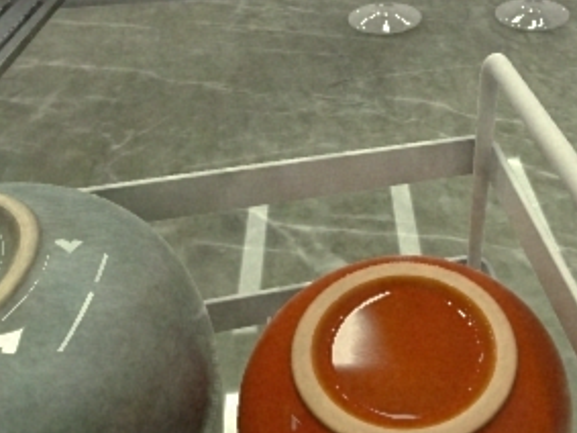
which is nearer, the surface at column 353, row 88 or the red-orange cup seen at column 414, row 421 the red-orange cup seen at column 414, row 421
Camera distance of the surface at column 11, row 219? approximately 0.133 meters
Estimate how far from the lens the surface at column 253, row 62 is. approximately 0.481 meters
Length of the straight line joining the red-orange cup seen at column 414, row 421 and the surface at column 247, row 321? approximately 0.110 meters
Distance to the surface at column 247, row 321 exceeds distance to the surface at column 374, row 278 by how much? approximately 0.074 meters
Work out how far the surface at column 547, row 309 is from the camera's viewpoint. approximately 0.243 meters
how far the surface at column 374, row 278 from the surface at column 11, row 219 approximately 0.080 meters
